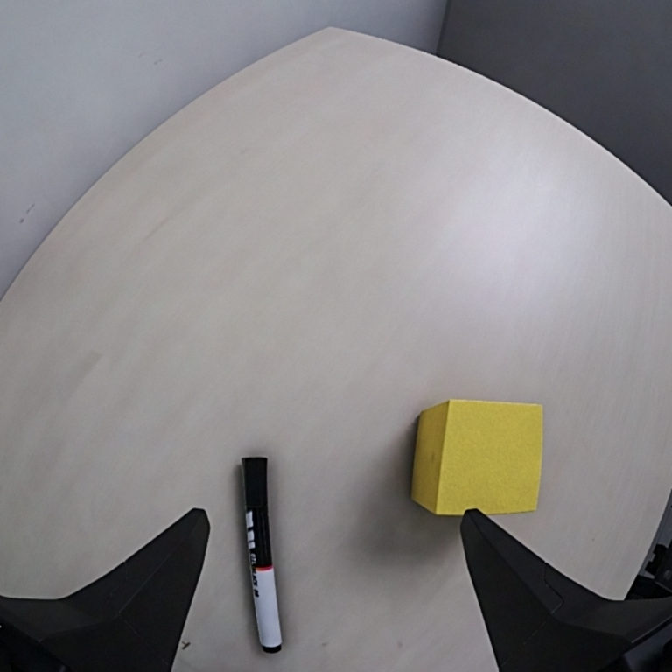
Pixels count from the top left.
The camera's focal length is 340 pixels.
What advance is still needed to bring the fingertips level with the yellow cube? Tell me briefly. -> 5.4 centimetres or so.
The gripper should point straight at the surface at (665, 304). How far must it move in each in-plane direction? Tell me briefly. -> Jog 37.1 centimetres right and 5.1 centimetres up.
Which side of the fingers is the yellow cube on, and how far over? Tell me briefly. -> Roughly 7.1 centimetres right for the yellow cube.
How far to go forward till I'm level with the surface at (665, 304)? Tell me briefly. -> Roughly 17.5 centimetres.
